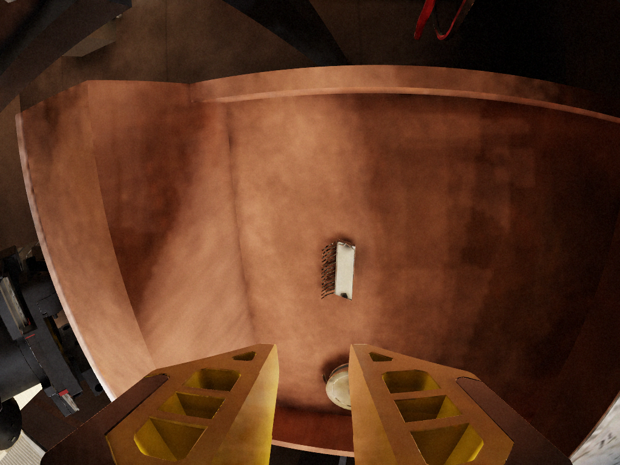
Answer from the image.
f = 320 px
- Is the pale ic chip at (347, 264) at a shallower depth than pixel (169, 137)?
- no
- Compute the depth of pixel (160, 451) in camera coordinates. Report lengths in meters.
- It's roughly 0.045 meters from the lens.
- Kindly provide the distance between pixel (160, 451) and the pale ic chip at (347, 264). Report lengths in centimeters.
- Close to 12.5 centimeters.
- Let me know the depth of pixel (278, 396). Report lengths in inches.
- Approximately 8.5 inches.
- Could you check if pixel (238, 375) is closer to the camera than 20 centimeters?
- yes
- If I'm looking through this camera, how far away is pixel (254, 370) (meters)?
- Pixel (254, 370) sits about 0.068 meters away.
